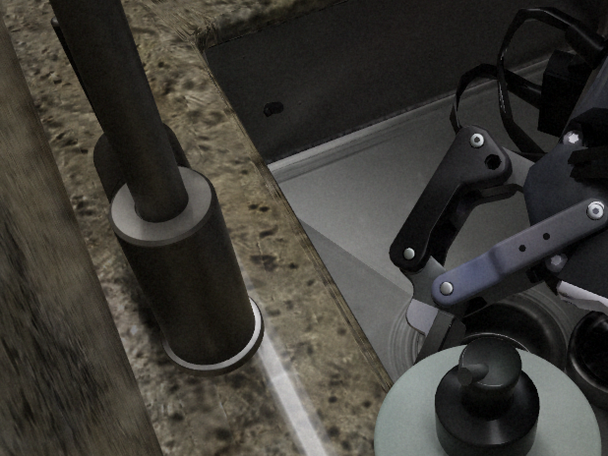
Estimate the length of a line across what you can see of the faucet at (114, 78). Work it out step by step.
Real span ≈ 2.3 cm
Endpoints: (86, 90), (143, 67)
Span in pixels = sqrt((143 - 86)^2 + (90 - 67)^2) = 61 px
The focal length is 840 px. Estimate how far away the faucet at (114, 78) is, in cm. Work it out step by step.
Depth = focal length * real span / span in pixels = 840 * 2.3 / 61 = 31.7 cm
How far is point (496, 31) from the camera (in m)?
0.759
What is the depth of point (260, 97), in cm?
70.0
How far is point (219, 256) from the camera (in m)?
0.397
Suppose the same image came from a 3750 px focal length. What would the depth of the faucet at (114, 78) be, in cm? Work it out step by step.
Depth = focal length * real span / span in pixels = 3750 * 2.3 / 61 = 141.4 cm
